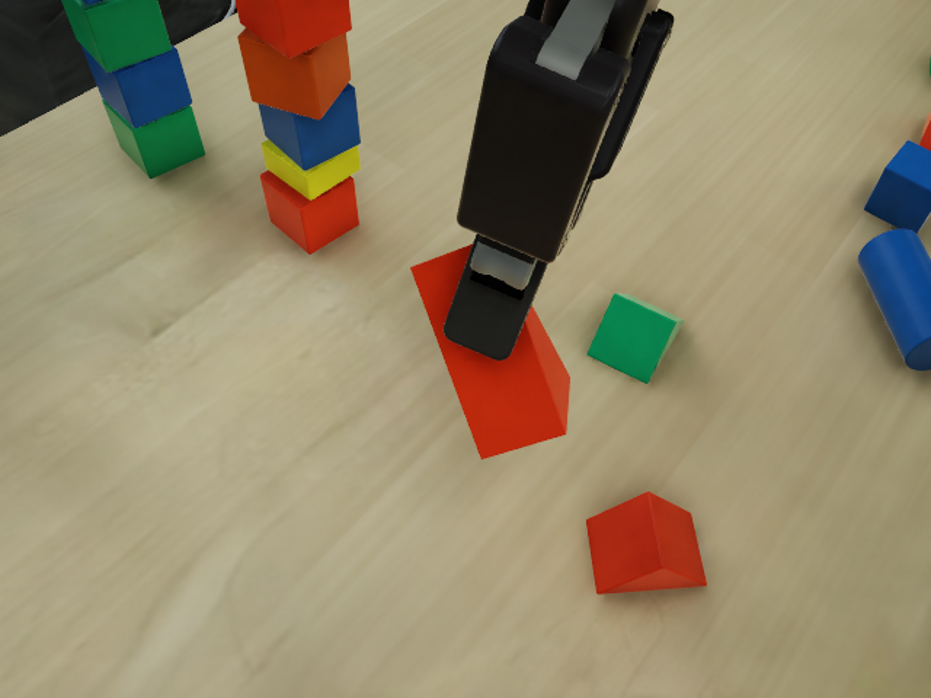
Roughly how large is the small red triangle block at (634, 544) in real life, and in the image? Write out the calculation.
Actual span ≈ 4.1 cm
Edge pixels: (590, 551), (696, 536)
Span in the image = √((696 − 590)² + (551 − 536)²) = 107 px
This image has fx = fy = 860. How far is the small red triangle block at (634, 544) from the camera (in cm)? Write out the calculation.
Depth = focal length × actual span ÷ span in the image = 860 × 4.1 ÷ 107 = 33.0 cm
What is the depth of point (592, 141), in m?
0.181
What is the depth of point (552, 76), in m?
0.173
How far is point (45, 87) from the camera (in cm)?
174.6
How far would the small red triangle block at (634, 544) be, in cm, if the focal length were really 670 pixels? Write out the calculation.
Depth = focal length × actual span ÷ span in the image = 670 × 4.1 ÷ 107 = 25.7 cm
